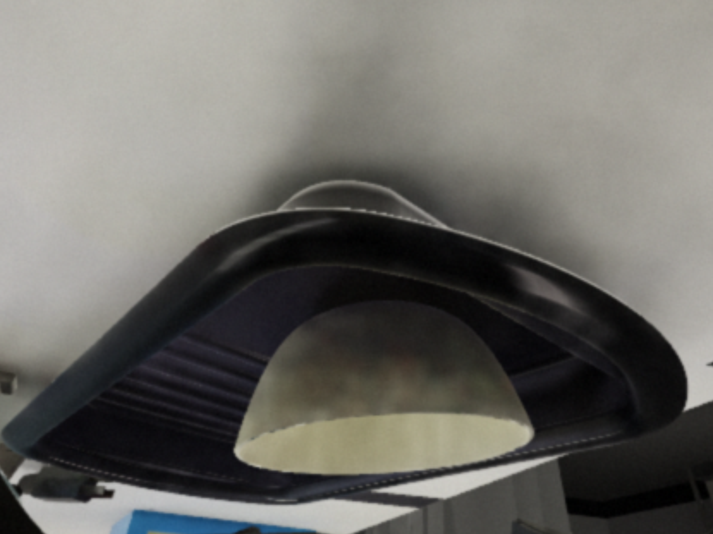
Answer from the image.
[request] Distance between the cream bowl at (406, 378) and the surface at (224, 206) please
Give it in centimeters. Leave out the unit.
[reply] 6.1
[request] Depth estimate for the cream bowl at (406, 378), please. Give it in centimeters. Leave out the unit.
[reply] 11.0
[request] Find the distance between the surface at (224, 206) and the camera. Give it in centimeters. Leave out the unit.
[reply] 12.3
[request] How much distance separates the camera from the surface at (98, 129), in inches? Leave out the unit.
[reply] 4.1
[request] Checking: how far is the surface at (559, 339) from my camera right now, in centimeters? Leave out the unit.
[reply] 12.2
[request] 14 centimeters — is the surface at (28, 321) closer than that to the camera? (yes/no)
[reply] no
